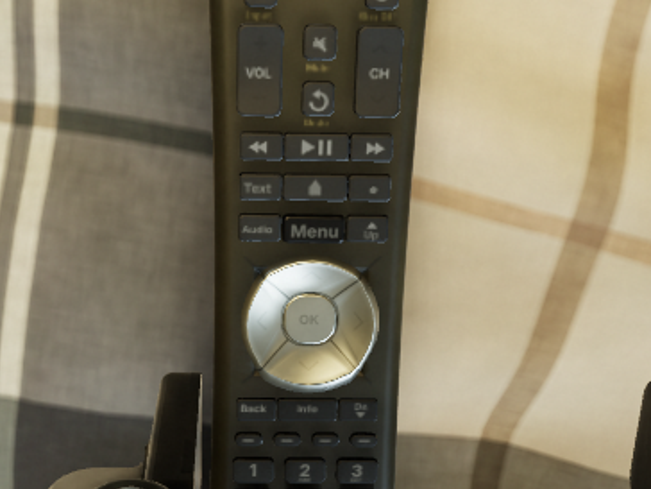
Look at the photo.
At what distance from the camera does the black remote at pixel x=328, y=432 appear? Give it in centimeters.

Approximately 24.6 cm.

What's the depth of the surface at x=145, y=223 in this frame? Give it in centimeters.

Approximately 25.5 cm.

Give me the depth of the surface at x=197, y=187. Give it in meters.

Approximately 0.253 m.

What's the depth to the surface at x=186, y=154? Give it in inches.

Approximately 9.9 in.

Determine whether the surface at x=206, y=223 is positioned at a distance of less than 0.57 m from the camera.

Yep.

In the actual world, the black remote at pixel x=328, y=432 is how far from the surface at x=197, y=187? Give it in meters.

Approximately 0.071 m.

